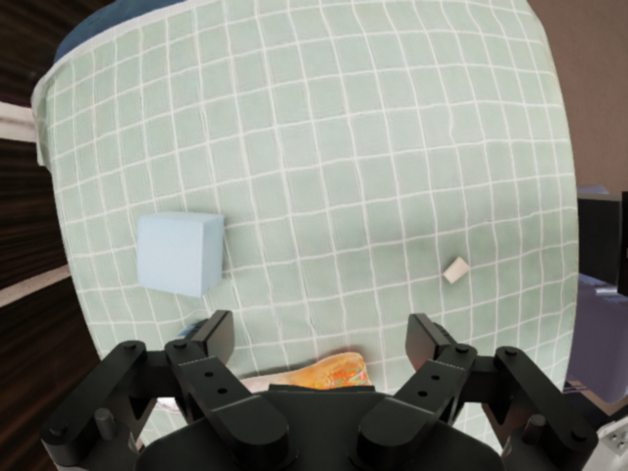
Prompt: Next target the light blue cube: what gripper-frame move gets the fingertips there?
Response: The fingertips need to go 116 mm left, 10 mm up and 111 mm forward.

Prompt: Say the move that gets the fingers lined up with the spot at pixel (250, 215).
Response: The offset is 74 mm left and 44 mm up.

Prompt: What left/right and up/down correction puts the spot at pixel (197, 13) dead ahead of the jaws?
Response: Shift 148 mm left and 295 mm up.

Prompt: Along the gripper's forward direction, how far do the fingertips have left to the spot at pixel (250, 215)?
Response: Around 181 mm forward.

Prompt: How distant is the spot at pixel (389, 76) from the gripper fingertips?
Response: About 279 mm straight-line.

